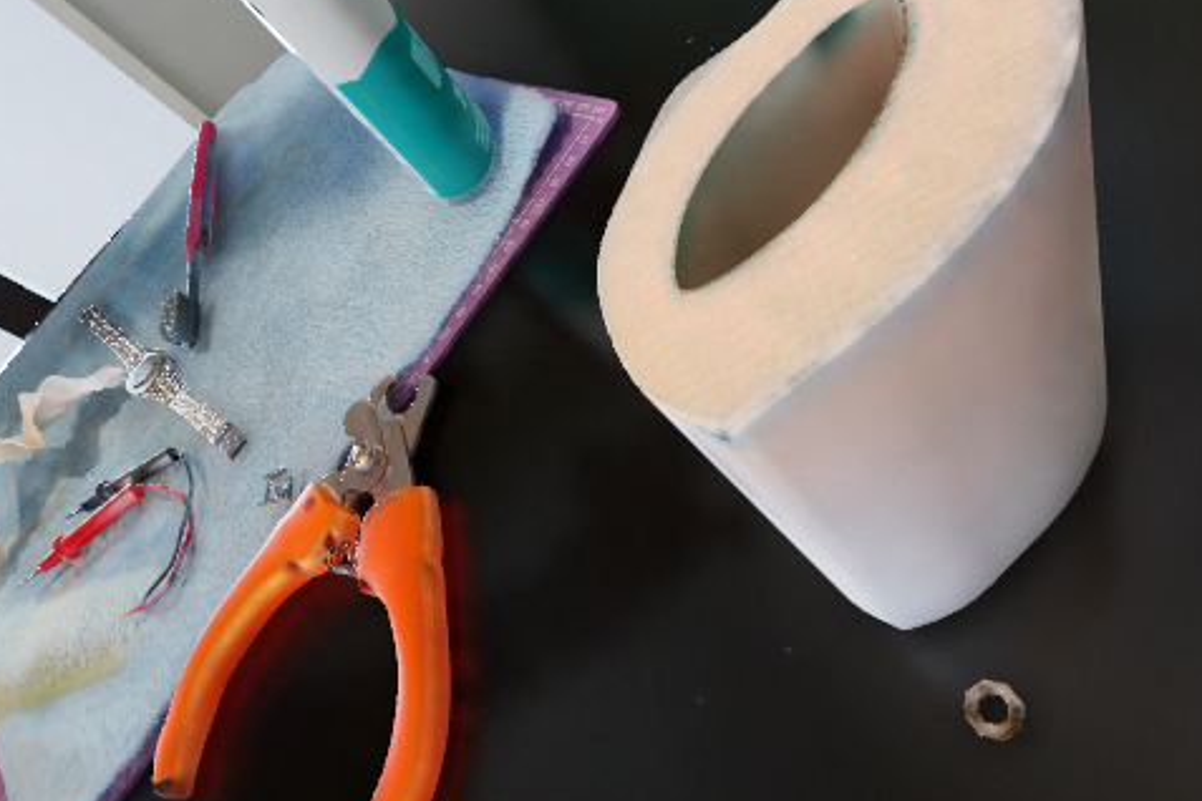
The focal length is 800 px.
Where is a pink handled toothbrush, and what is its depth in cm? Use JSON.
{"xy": [172, 318], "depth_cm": 35.1}
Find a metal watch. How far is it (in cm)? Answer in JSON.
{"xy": [147, 366], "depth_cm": 36.6}
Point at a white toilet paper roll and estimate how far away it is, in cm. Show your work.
Position in the image: (900, 326)
Opposite edges: (710, 458), (1088, 80)
Span in the image = sqrt((1088 - 710)**2 + (458 - 80)**2) = 535 px
Real span ~ 6.4 cm
Depth = focal length * real span / span in the image = 800 * 6.4 / 535 = 9.6 cm
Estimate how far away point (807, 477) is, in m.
0.11
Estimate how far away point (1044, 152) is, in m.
0.09
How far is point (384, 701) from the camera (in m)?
0.23
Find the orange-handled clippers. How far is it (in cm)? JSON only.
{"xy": [298, 542], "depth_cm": 25.3}
